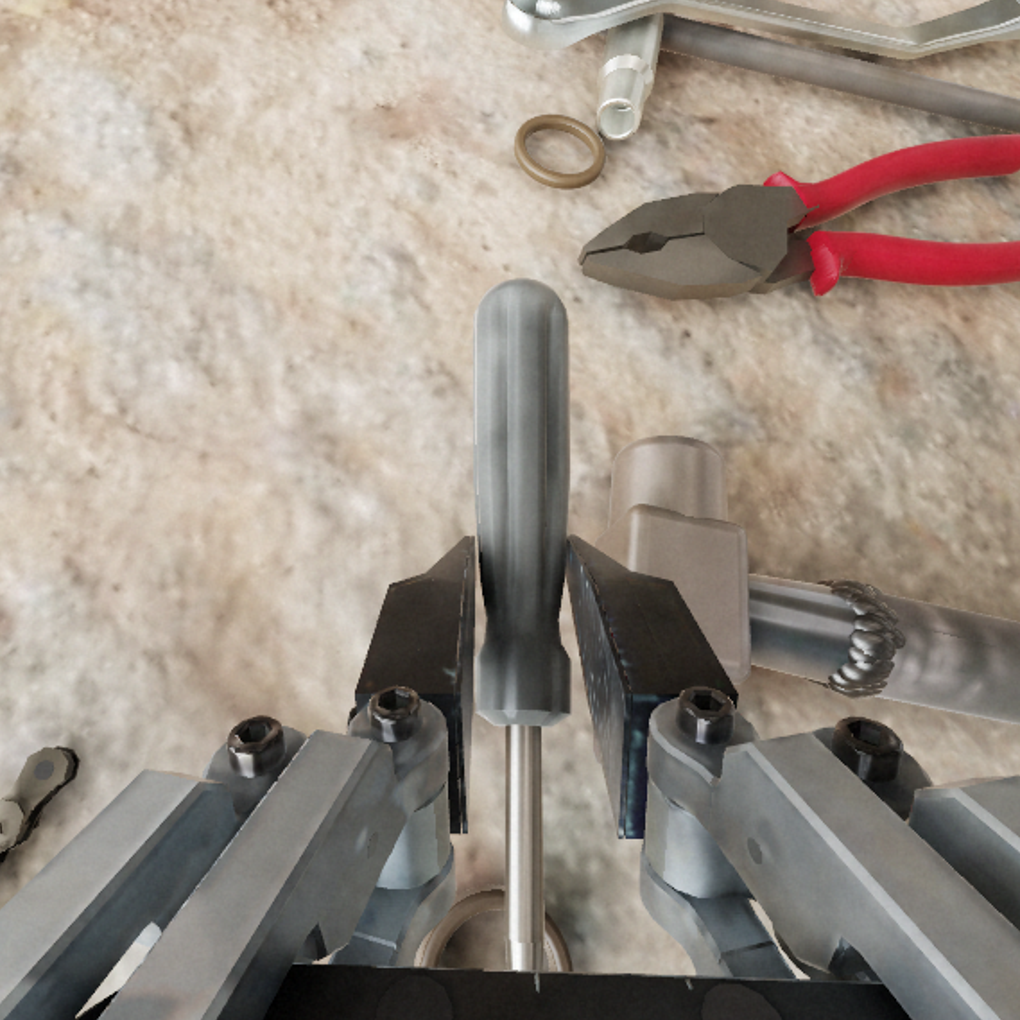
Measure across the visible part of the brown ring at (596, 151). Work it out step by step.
Actual size ≈ 3.3 cm
Edge pixels: (518, 130), (600, 171)
Size in the image = sqrt((600 - 518)^2 + (171 - 130)^2) = 92 px
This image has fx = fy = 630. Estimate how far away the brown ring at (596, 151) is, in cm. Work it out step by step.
Depth = focal length * actual size / size in the image = 630 * 3.3 / 92 = 22.6 cm
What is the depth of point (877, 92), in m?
0.259
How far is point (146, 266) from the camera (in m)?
0.191
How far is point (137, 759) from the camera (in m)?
0.142
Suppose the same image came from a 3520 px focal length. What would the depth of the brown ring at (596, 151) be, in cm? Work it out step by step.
Depth = focal length * actual size / size in the image = 3520 * 3.3 / 92 = 126.3 cm
